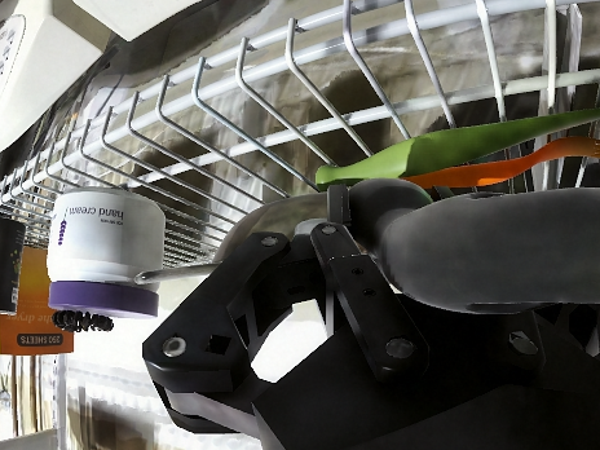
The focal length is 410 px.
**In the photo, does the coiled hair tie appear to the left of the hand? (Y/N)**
Y

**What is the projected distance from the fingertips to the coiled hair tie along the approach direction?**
Roughly 3.7 cm ahead of the tips.

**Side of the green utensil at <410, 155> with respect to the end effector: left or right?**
Going by the photo, right.

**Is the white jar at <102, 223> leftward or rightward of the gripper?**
Easy: left.

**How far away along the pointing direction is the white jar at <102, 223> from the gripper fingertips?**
7.2 cm along the approach axis.

